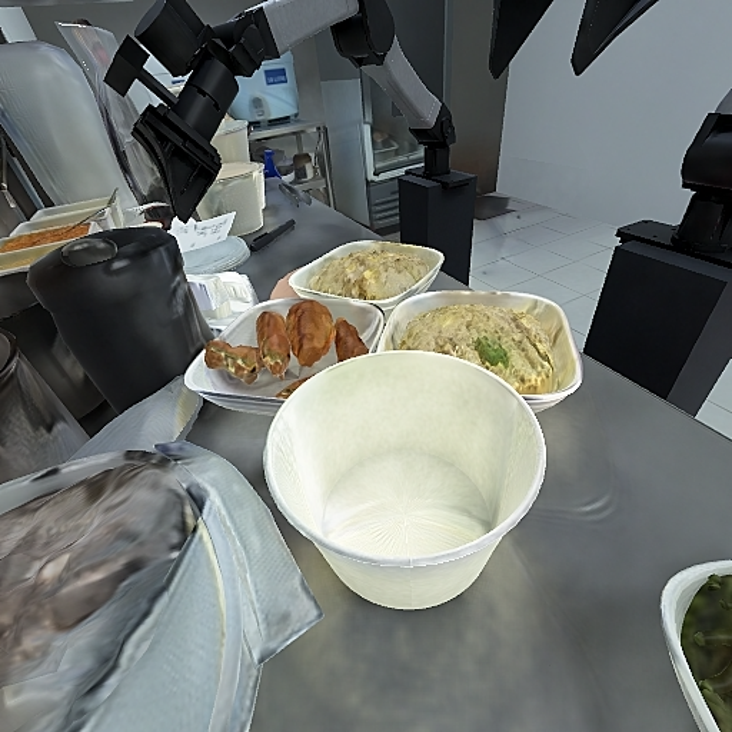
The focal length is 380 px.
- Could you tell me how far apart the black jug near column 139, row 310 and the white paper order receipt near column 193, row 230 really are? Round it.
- around 34 cm
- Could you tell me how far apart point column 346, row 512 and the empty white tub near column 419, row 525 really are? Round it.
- around 5 cm
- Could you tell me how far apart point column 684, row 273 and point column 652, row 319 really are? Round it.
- around 7 cm
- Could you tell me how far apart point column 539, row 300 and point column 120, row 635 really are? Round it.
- around 36 cm
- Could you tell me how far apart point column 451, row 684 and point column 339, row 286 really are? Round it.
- around 33 cm
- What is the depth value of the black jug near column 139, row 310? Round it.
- around 28 cm
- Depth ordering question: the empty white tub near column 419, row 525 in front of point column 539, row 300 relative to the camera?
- yes
